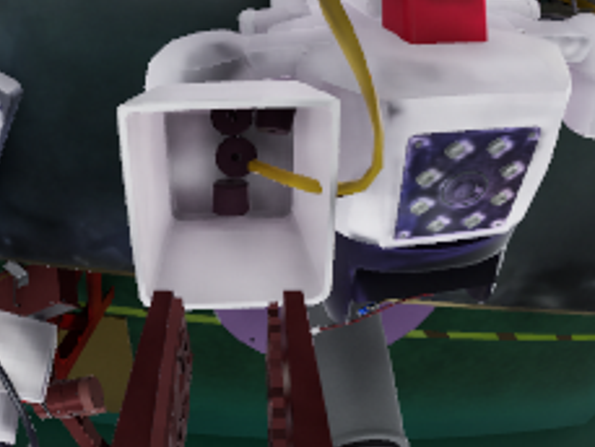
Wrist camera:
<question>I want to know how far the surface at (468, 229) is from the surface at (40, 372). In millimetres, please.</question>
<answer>My estimate is 259 millimeters.</answer>
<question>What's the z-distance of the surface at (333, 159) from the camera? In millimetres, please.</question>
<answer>That's 111 millimeters.</answer>
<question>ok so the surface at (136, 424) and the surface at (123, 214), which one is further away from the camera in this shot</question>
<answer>That's the surface at (123, 214).</answer>
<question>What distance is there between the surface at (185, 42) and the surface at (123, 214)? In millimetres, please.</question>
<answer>~238 millimeters</answer>
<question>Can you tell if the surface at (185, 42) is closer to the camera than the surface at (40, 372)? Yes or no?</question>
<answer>yes</answer>
